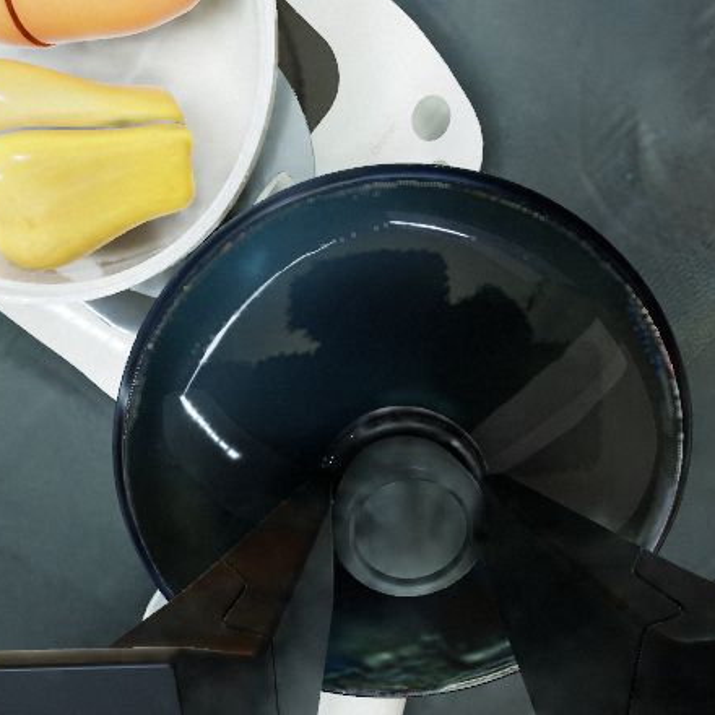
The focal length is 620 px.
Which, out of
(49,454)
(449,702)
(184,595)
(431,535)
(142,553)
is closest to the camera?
(184,595)

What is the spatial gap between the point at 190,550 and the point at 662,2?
23.3cm

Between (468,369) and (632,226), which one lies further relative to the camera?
(632,226)

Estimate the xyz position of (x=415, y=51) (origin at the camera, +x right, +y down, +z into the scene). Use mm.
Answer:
(17, -90, 194)

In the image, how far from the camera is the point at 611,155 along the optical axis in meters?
0.236

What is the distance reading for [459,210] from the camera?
0.108 m

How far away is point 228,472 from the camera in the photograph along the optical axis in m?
0.113

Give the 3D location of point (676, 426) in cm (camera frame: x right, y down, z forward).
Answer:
(6.0, 1.3, 11.7)

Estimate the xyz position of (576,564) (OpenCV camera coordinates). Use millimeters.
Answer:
(25, 24, 71)

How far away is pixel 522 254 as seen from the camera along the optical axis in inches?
4.25

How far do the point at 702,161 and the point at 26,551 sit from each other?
0.318m

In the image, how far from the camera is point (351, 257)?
108 mm

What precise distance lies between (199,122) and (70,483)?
160 millimetres

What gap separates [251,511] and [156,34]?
147 mm

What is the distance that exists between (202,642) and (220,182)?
16.5 cm

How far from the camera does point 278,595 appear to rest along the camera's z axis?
6.5 cm

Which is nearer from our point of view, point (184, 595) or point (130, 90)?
point (184, 595)

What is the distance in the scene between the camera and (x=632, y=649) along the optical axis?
2.34 inches

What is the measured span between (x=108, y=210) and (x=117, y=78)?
0.051 m

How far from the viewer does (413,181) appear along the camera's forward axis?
0.363ft

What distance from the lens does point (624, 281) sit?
11.4 centimetres

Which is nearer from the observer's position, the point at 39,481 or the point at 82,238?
the point at 82,238

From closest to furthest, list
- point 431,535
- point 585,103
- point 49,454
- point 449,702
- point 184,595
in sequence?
point 184,595 → point 431,535 → point 585,103 → point 49,454 → point 449,702
